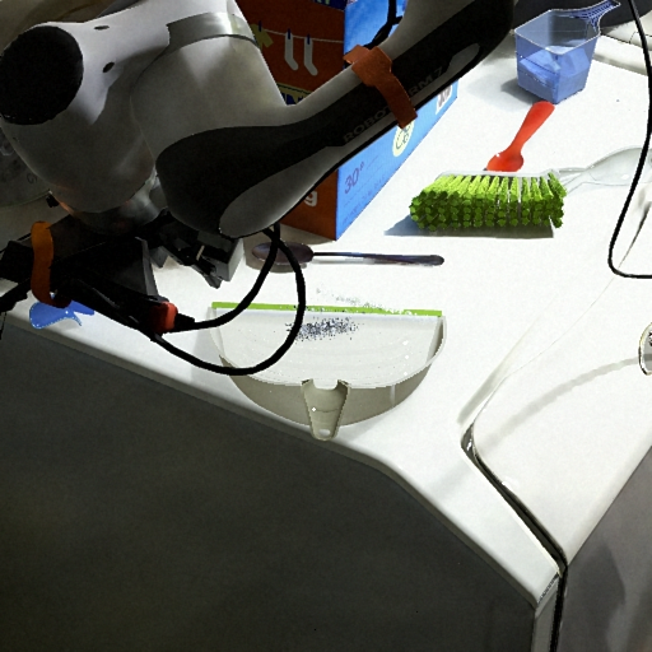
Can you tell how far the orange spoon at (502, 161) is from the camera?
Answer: Approx. 2.14 meters.
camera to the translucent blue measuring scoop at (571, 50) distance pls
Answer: Approx. 2.19 meters.
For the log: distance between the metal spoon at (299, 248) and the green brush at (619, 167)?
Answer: Approx. 0.34 meters.
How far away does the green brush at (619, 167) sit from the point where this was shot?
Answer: Approx. 2.13 meters.
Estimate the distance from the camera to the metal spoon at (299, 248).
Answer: Approx. 2.01 meters.
